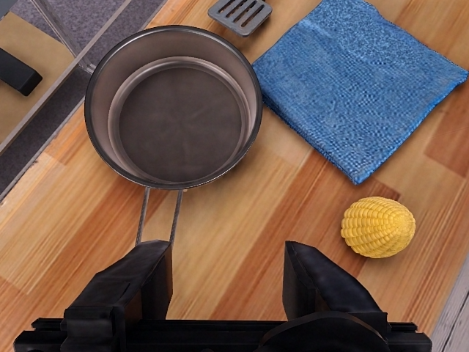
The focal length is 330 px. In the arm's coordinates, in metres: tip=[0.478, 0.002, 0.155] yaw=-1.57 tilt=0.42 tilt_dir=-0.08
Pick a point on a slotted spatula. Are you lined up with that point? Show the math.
Slotted spatula: at (215, 7)
Where the gripper would land: (226, 261)
Offset right in the picture: about -0.007 m
Offset up in the picture: about 0.161 m
Picture right, in the arm's axes = (cos(yaw), sin(yaw)) = (cos(-1.57), sin(-1.57)) = (0.001, -1.000)
Picture up, in the arm's axes = (-sin(yaw), cos(yaw)) = (1.000, 0.001)
Move = offset right * picture right + offset up * picture up = -0.007 * (0.001, -1.000) + 0.161 * (1.000, 0.001) = (0.161, 0.007) m
Goal = tip + move = (0.478, 0.002) + (0.161, 0.007) = (0.639, 0.009) m
Distance to move = sqrt(0.161^2 + 0.007^2) = 0.161 m
Lined up (within 0.02 m)? 0.161 >= 0.02, so no
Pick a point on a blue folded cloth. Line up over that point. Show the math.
Blue folded cloth: at (340, 104)
Where the gripper would land: (226, 261)
Offset right in the picture: about 0.072 m
Offset up in the picture: about 0.096 m
Picture right, in the arm's axes = (cos(yaw), sin(yaw)) = (cos(-1.57), sin(-1.57)) = (0.001, -1.000)
Picture up, in the arm's axes = (-sin(yaw), cos(yaw)) = (1.000, 0.001)
Move = offset right * picture right + offset up * picture up = 0.072 * (0.001, -1.000) + 0.096 * (1.000, 0.001) = (0.096, -0.072) m
Goal = tip + move = (0.478, 0.002) + (0.096, -0.072) = (0.574, -0.070) m
Distance to move = sqrt(0.096^2 + (-0.072)^2) = 0.120 m
Lined up before moving (within 0.02 m)? 0.120 >= 0.02, so no
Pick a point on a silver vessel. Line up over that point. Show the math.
Silver vessel: at (198, 100)
Where the gripper would land: (226, 261)
Offset right in the picture: about -0.018 m
Offset up in the picture: about 0.101 m
Picture right, in the arm's axes = (cos(yaw), sin(yaw)) = (cos(-1.57), sin(-1.57)) = (0.001, -1.000)
Picture up, in the arm's axes = (-sin(yaw), cos(yaw)) = (1.000, 0.001)
Move = offset right * picture right + offset up * picture up = -0.018 * (0.001, -1.000) + 0.101 * (1.000, 0.001) = (0.101, 0.018) m
Goal = tip + move = (0.478, 0.002) + (0.101, 0.018) = (0.579, 0.020) m
Distance to move = sqrt(0.101^2 + 0.018^2) = 0.103 m
Lined up before moving (within 0.02 m)? 0.103 >= 0.02, so no
